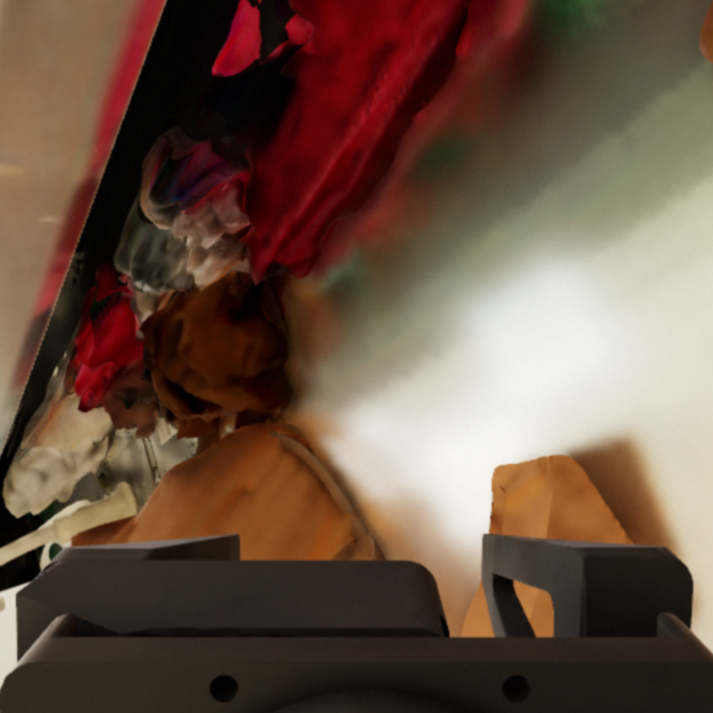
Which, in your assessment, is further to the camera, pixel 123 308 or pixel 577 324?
pixel 123 308

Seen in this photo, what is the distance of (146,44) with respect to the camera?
0.14 meters

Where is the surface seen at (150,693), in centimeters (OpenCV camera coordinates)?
(-2.8, 4.6, 9.2)

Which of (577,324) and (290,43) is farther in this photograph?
(290,43)

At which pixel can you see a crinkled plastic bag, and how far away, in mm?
[196,203], 384 mm

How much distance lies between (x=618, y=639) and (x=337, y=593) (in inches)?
1.69

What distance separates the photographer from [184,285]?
0.49 m

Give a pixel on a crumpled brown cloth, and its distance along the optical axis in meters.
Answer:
(195,349), 0.480 meters

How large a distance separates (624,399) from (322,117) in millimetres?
221

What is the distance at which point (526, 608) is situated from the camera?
12.15 inches

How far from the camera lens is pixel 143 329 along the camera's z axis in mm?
500

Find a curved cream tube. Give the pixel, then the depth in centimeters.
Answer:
(40, 540), 77.8 centimeters

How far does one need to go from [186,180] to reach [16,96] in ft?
0.92

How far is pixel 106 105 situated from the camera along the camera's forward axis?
147 mm

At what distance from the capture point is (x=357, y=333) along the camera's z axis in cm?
42.6

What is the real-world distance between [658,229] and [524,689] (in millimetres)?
216

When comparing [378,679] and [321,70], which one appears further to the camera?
[321,70]

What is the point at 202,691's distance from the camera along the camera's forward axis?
0.09 meters

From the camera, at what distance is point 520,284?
12.51 inches

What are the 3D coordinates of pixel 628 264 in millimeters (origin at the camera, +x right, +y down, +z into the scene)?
(113, -38, 272)
